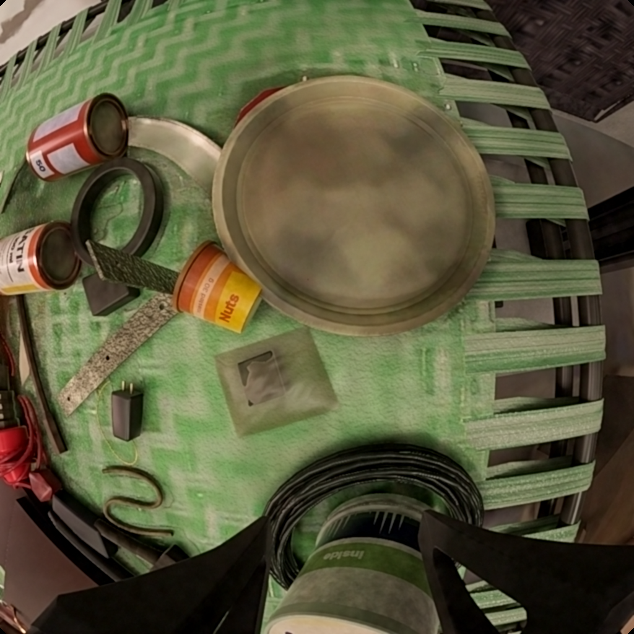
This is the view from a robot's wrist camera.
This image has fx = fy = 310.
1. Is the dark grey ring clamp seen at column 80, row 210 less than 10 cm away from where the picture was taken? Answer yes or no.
no
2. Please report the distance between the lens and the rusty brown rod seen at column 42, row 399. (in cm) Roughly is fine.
24 cm
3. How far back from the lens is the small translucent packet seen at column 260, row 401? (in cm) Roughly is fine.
22 cm
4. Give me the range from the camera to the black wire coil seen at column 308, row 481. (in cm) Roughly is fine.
21 cm
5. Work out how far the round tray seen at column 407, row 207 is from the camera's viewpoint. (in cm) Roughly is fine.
22 cm
